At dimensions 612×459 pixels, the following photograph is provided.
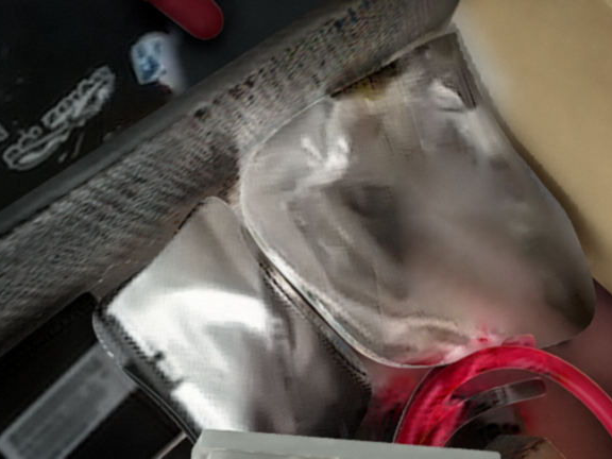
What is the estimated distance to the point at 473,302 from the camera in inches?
8.42

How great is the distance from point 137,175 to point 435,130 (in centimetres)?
9.3

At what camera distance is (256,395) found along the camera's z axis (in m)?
0.197

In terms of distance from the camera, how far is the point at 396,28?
20.1 centimetres

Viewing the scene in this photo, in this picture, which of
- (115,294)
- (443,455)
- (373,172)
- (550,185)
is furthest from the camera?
(550,185)

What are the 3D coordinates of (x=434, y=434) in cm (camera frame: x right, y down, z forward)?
(3.4, 5.4, 20.4)

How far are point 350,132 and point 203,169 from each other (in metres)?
0.043

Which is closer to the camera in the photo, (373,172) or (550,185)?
(373,172)

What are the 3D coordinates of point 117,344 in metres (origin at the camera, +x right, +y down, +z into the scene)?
(-0.045, 0.027, 0.184)

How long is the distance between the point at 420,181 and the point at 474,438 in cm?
8.5

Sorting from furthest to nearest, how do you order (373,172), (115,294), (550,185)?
1. (550,185)
2. (373,172)
3. (115,294)

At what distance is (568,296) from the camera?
0.226m

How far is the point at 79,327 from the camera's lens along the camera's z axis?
208mm

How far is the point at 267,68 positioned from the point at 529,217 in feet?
0.351

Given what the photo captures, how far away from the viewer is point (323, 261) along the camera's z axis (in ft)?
0.665

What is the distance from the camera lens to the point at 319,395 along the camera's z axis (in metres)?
0.212

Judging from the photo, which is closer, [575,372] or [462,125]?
[575,372]

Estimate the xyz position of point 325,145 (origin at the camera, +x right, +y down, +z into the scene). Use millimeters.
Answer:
(5, -23, 209)

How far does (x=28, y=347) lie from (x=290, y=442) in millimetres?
123

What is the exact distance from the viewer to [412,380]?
24.6 centimetres

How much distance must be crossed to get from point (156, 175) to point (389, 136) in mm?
71

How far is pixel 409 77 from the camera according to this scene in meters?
0.219

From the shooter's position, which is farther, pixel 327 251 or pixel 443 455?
pixel 327 251
